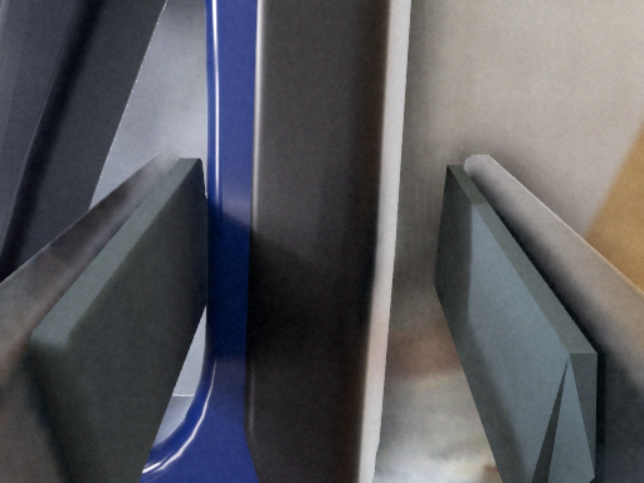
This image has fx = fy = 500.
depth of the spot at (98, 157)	3.4 inches.
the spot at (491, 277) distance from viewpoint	2.1 inches.
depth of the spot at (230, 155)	2.4 inches.
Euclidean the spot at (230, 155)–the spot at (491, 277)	1.3 inches.
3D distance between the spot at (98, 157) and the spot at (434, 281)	2.4 inches.
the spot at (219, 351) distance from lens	2.5 inches.
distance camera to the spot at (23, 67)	2.9 inches.
